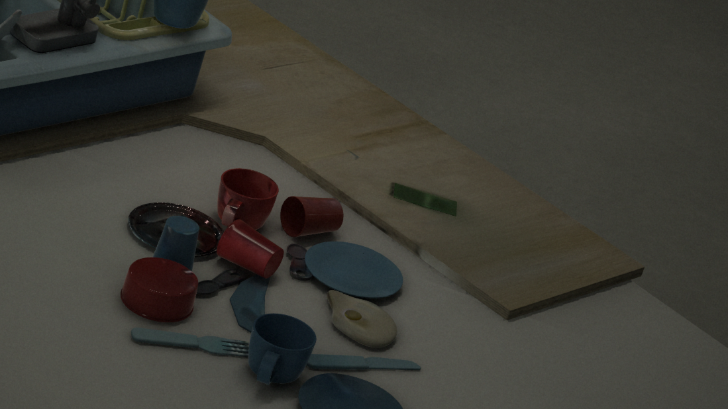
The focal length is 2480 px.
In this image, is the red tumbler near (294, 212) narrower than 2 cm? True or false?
false

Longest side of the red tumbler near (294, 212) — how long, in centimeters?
From one end to the other, the red tumbler near (294, 212) is roughly 6 cm.

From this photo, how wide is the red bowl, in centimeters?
Edge to edge, the red bowl spans 7 cm.

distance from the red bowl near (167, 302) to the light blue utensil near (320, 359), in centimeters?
The distance of the red bowl near (167, 302) from the light blue utensil near (320, 359) is about 15 cm.

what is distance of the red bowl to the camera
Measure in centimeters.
The red bowl is at a depth of 226 cm.

